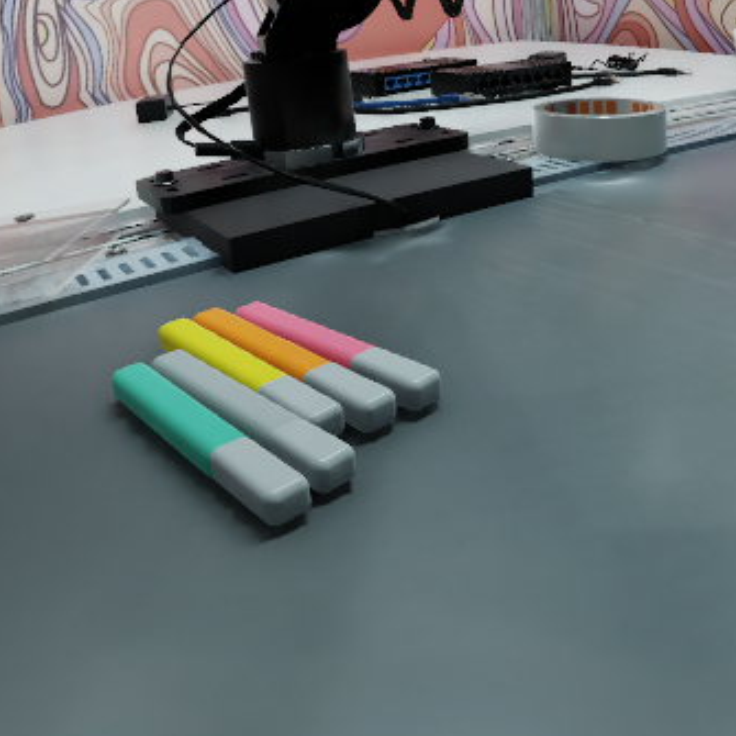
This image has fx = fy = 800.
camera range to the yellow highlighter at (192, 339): 27 centimeters
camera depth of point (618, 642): 15 centimeters
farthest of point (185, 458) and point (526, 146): point (526, 146)
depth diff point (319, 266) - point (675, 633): 21 centimeters
